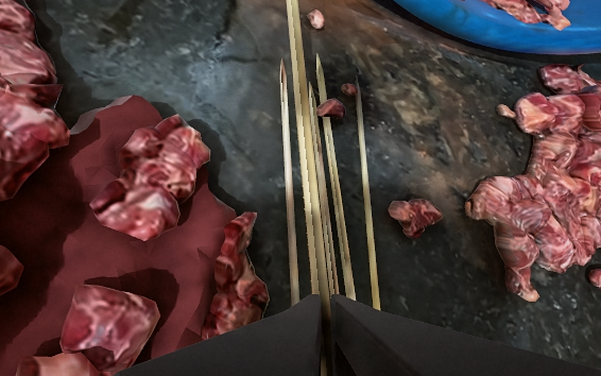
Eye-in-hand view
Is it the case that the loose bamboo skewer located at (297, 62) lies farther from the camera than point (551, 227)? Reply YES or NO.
NO

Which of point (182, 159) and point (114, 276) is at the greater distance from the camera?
Point (182, 159)

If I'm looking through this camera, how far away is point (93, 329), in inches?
About 4 inches

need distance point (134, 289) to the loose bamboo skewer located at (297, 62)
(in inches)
About 4 inches

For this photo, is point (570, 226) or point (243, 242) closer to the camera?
Point (243, 242)

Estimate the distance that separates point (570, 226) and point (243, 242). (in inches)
About 9 inches

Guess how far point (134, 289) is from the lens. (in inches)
About 5 inches

